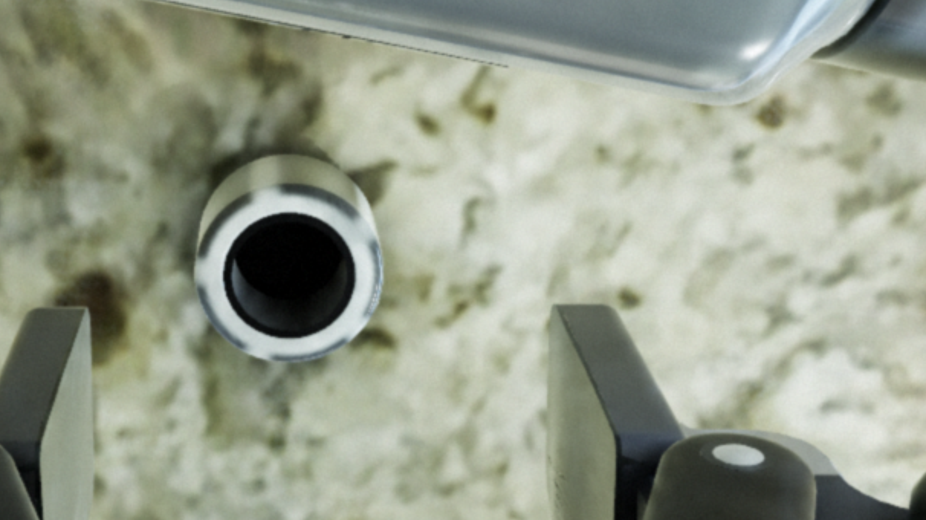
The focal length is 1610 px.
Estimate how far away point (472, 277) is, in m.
0.21
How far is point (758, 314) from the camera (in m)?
0.21
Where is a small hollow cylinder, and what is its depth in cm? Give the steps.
Location: (284, 262)
Opposite edges: (288, 154), (288, 362)
Apparent size = 362 - 154 = 208 px
Actual size ~ 2.6 cm
Depth = focal length * actual size / apparent size = 1610 * 2.6 / 208 = 20.1 cm
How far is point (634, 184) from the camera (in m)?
0.21
